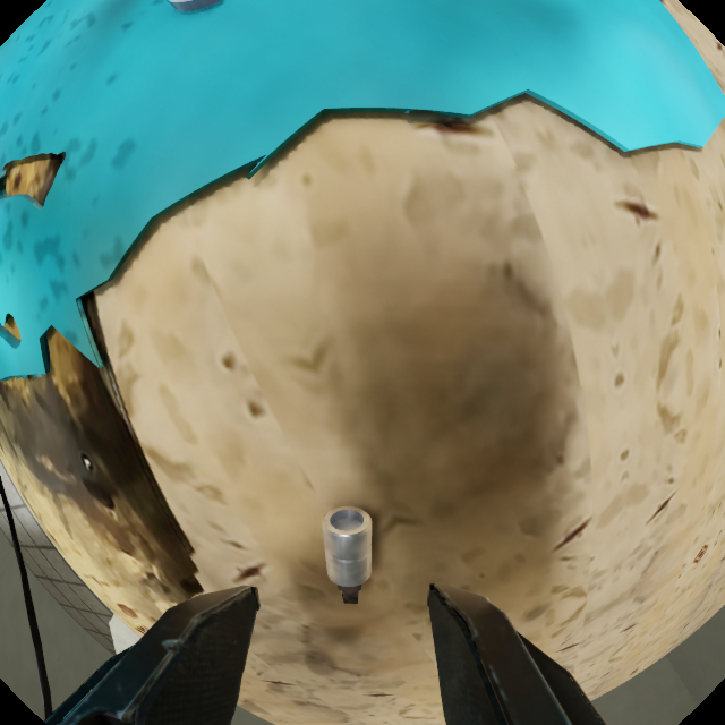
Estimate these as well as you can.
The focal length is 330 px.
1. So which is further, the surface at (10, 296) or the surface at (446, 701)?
It would be the surface at (10, 296).
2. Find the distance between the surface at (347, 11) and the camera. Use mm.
Approximately 47mm.
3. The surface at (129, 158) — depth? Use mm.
Maybe 55mm.
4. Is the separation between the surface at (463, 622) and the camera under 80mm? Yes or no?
Yes.
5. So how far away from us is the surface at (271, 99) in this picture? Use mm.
It's roughly 53mm from the lens.
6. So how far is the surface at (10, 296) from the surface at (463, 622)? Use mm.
146mm
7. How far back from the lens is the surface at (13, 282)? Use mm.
61mm or so.
